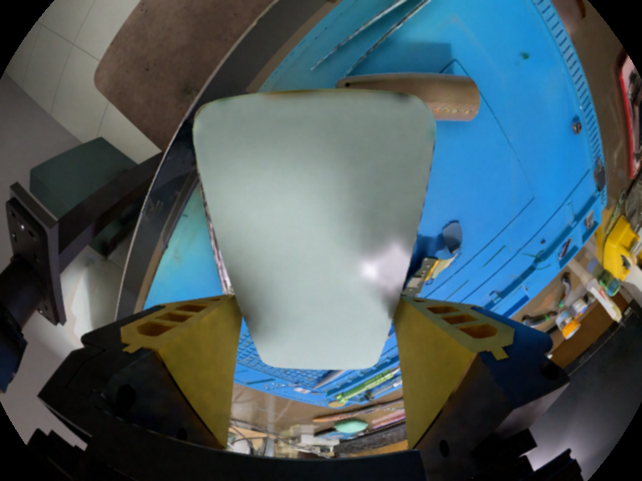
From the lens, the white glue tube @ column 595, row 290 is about 205 millimetres away.
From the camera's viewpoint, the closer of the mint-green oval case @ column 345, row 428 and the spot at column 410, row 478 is the spot at column 410, row 478.
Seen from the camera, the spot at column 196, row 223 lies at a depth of 135 millimetres.
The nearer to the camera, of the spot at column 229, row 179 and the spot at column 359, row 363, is the spot at column 229, row 179.
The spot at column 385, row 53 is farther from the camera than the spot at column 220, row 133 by 33 millimetres.
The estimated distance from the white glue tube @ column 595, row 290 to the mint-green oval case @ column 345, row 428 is 483 millimetres.
